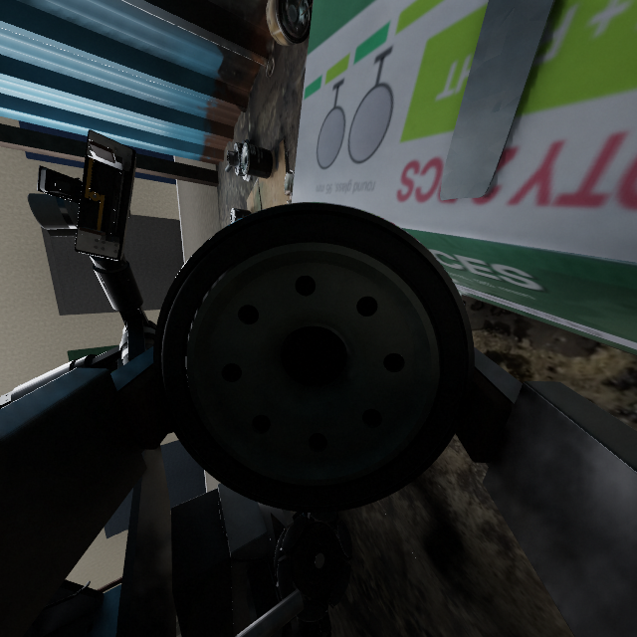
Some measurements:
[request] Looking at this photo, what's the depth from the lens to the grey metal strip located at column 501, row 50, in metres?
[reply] 0.084 m
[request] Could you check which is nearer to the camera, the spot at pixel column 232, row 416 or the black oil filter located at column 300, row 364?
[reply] The spot at pixel column 232, row 416
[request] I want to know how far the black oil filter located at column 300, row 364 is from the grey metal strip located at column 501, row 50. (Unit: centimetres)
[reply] 13.4 cm
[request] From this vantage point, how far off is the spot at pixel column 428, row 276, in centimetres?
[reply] 4.4 cm
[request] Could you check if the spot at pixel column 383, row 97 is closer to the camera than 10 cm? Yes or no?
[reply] No
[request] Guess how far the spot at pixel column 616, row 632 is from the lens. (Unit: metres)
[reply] 0.026 m
